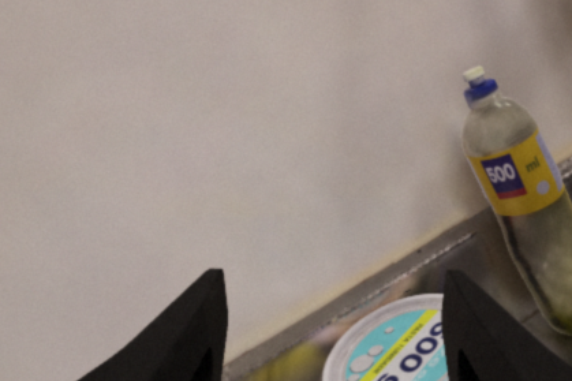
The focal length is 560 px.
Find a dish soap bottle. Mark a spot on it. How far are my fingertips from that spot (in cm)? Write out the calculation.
Where the fingertips would meet: at (334, 293), depth ≈ 11.4 cm
Dish soap bottle: at (533, 208), depth ≈ 40.9 cm
Ahead = object depth - fingertip depth = 40.9 - 11.4 = 29.5 cm
Right of the fingertips ≈ 14.9 cm
Down from the fingertips ≈ 3.2 cm
Straight-line distance = sqrt(ahead^2 + right^2 + down^2) = sqrt(29.5^2 + 14.9^2 + 3.2^2) = 33.2 cm
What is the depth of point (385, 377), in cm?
36.9
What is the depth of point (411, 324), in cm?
41.0
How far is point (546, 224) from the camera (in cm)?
41.2
